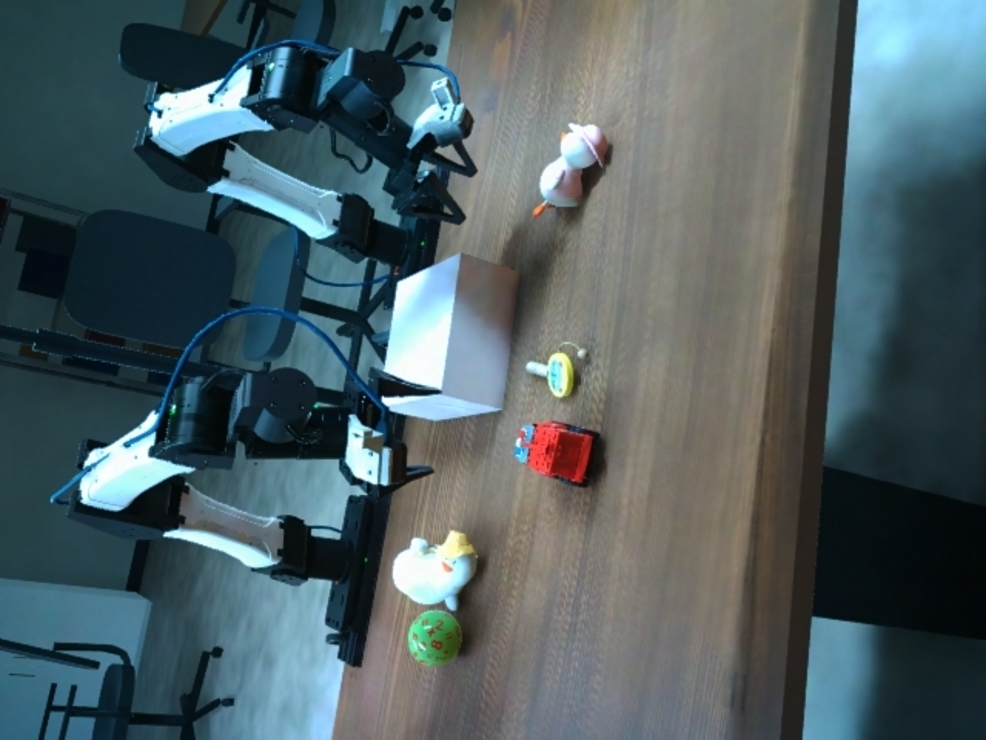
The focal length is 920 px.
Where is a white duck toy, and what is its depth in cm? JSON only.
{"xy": [412, 575], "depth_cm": 115.1}
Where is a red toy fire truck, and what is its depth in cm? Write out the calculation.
Position in the image: (547, 452)
Endpoints: (517, 441), (593, 460)
Size in the image = √((593 - 517)² + (460 - 441)²) = 78 px
Actual size ≈ 8.3 cm
Depth = focal length × actual size / size in the image = 920 × 8.3 / 78 = 97.9 cm
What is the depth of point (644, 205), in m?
1.02
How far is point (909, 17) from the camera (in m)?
1.71
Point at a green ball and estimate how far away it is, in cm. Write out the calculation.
Position in the image: (442, 639)
Endpoints: (435, 610), (435, 665)
Size in the image = 665 - 610 = 55 px
Actual size ≈ 6.4 cm
Depth = focal length × actual size / size in the image = 920 × 6.4 / 55 = 107.1 cm
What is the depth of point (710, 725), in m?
0.77
